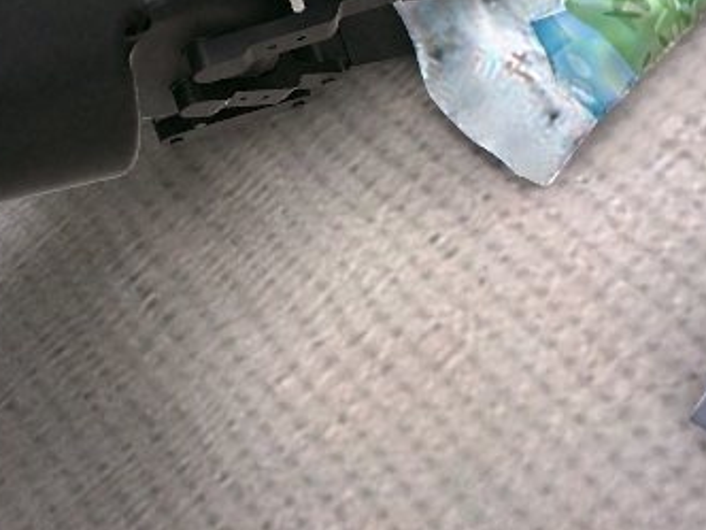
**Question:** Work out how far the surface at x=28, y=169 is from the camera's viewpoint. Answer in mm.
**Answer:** Approximately 214 millimetres.

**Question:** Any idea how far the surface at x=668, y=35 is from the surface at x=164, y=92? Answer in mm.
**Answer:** Around 174 millimetres, point to point.

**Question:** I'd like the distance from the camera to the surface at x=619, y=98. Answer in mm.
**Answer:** 284 millimetres or so.

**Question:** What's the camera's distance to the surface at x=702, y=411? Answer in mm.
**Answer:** 233 millimetres from the camera.

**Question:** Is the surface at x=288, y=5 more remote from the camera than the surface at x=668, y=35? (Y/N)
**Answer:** N

